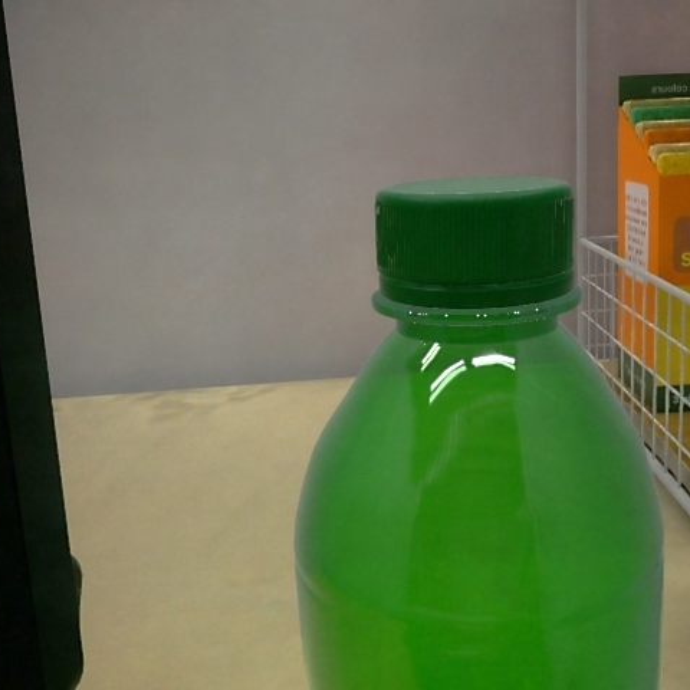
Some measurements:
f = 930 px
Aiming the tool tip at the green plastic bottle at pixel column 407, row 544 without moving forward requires 0.0 cm to the left and 0.5 cm down.
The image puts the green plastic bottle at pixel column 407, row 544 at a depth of 12.6 cm.
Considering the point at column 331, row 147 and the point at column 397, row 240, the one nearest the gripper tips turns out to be the point at column 397, row 240.
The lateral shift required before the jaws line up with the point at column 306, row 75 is 6.9 cm to the left.
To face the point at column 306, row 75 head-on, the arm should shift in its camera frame up.
